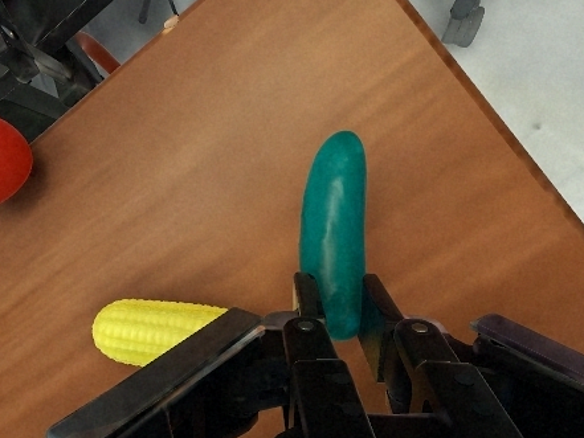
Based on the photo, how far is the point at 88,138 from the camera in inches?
9.32

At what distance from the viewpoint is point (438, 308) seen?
8.54 inches

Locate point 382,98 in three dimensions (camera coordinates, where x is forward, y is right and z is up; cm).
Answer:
(22.3, 4.1, 5.6)

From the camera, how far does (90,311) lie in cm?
23.4

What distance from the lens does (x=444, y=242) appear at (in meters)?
0.22

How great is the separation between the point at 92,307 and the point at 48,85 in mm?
1008

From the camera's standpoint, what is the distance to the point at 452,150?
21.9 cm

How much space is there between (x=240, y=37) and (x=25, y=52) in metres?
0.14

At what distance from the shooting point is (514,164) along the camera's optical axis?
216 millimetres

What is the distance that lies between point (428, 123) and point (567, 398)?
5.59 inches

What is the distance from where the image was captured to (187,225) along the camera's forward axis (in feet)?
0.75

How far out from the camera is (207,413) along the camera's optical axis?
0.11 m

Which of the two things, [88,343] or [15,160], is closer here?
[15,160]

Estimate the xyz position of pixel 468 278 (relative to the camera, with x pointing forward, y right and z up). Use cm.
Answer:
(21.6, 7.9, -2.8)

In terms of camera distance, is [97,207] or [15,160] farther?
[97,207]

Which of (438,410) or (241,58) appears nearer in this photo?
(438,410)

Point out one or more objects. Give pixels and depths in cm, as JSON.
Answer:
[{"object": "clamp", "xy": [68, 74], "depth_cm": 31.3}, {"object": "green cucumber", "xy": [331, 219], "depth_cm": 16.1}]

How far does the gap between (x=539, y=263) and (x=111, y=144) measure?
0.21m
